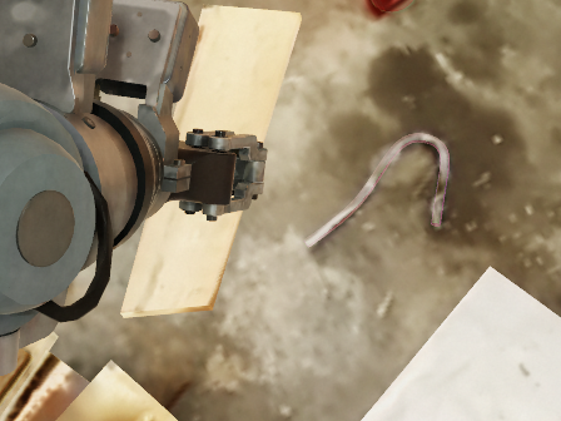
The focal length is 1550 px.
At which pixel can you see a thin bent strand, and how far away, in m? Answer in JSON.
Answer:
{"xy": [440, 183], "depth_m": 0.857}

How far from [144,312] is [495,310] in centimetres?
18.6

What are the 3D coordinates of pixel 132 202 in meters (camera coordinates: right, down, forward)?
(-0.061, -0.003, 0.640)

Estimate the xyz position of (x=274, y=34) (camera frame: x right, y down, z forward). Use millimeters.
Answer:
(-3, -98, 861)

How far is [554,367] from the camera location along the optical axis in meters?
0.807

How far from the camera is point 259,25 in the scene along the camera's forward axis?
2.837ft

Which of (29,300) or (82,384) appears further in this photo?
(82,384)

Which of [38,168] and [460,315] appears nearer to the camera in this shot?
[38,168]

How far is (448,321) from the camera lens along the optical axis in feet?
2.715

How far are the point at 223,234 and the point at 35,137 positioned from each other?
0.296 meters

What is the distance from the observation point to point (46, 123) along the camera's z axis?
54.1 centimetres

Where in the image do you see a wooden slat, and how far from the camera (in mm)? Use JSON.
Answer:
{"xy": [39, 346], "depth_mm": 827}

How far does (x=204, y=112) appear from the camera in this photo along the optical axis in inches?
33.37

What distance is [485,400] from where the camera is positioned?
806mm

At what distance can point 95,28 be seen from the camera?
0.602 metres

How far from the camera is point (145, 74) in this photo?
69.0cm

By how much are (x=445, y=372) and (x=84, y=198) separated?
0.332 m

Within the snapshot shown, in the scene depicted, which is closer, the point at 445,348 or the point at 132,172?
the point at 132,172

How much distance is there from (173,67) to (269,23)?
0.593 ft
